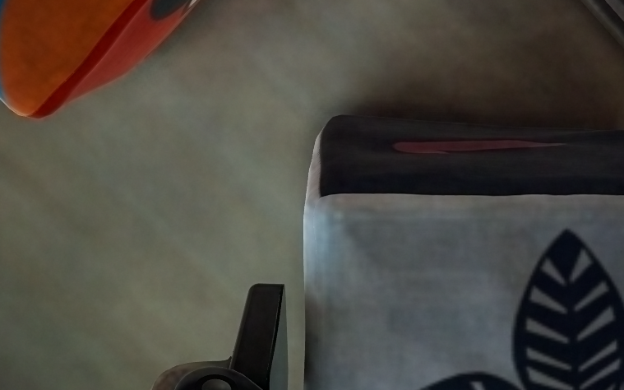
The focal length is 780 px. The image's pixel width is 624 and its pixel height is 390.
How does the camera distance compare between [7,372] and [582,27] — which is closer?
[582,27]

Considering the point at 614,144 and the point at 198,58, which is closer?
the point at 614,144

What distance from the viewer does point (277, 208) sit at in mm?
214

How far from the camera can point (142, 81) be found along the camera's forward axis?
8.08 inches

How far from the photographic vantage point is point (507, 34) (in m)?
0.199

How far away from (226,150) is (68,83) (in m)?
0.083

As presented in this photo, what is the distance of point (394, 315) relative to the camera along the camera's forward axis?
13.6 cm

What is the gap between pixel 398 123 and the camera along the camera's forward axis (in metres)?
0.191

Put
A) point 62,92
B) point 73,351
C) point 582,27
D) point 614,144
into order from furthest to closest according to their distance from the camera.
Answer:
point 73,351 → point 582,27 → point 614,144 → point 62,92

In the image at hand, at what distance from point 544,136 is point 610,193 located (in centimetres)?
4.4

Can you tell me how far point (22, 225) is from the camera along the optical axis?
0.217 meters

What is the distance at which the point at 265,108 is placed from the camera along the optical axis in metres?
0.206

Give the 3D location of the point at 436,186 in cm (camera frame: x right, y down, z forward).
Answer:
(2.2, -0.1, 13.5)

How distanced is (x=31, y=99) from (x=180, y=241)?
3.73 inches

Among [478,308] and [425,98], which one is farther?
[425,98]

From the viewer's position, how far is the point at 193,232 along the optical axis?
0.216 metres

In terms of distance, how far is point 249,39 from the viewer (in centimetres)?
20.1

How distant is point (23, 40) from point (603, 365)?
11.2cm

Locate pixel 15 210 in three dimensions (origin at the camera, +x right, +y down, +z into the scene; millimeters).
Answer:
(-81, 4, 216)

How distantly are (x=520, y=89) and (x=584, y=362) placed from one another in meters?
0.087

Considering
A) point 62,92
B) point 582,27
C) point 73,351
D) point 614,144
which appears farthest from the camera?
point 73,351

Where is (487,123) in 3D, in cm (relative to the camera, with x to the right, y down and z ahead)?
(4.6, -1.9, 20.6)
